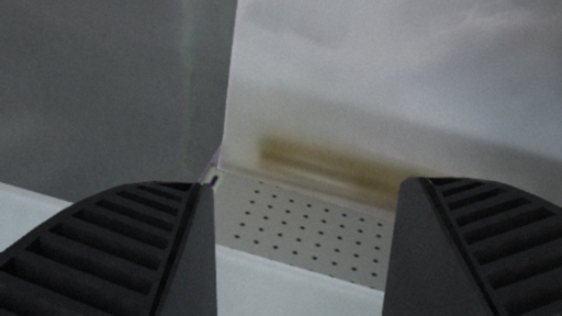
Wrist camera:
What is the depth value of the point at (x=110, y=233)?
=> approximately 6 cm
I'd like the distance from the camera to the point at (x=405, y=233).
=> approximately 7 cm
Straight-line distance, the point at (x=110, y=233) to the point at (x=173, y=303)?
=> approximately 1 cm
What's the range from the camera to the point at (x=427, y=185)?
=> approximately 7 cm
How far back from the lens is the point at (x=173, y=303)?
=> approximately 5 cm
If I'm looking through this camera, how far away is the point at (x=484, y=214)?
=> approximately 6 cm
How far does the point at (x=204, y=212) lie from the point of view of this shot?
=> approximately 7 cm
